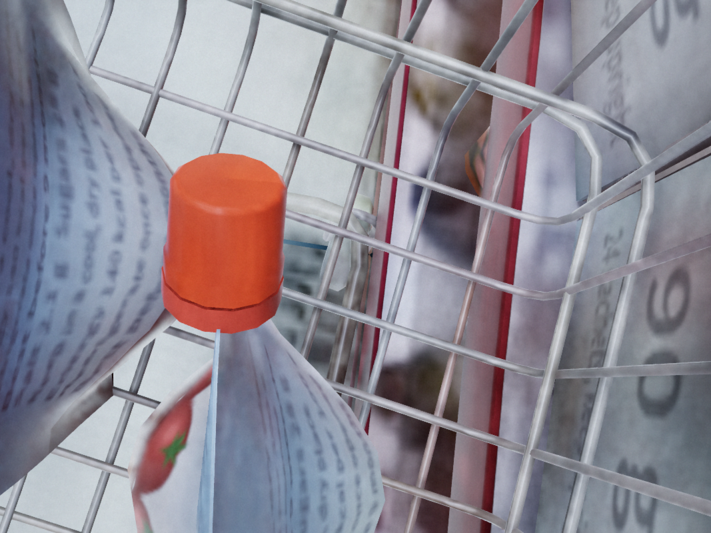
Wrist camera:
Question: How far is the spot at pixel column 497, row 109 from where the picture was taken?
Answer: 0.391 meters

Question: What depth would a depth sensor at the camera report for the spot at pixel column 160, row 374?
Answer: 0.794 meters

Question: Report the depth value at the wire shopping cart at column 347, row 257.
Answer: 0.750 meters

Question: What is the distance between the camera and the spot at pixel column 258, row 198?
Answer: 0.131 meters

